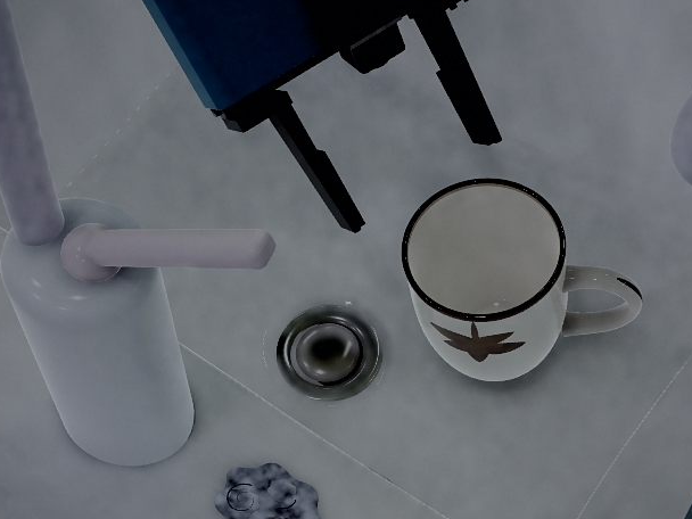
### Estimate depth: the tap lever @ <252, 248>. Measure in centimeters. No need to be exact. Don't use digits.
thirty-nine centimetres

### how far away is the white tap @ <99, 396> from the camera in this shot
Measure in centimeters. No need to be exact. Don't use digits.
forty-nine centimetres

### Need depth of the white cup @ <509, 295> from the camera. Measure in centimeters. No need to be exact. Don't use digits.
seventy-four centimetres

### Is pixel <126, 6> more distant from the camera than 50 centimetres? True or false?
true

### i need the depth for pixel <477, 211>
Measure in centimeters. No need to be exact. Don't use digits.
seventy centimetres

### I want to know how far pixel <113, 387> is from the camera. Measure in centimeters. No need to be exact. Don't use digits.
forty-eight centimetres

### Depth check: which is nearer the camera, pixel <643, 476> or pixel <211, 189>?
pixel <643, 476>

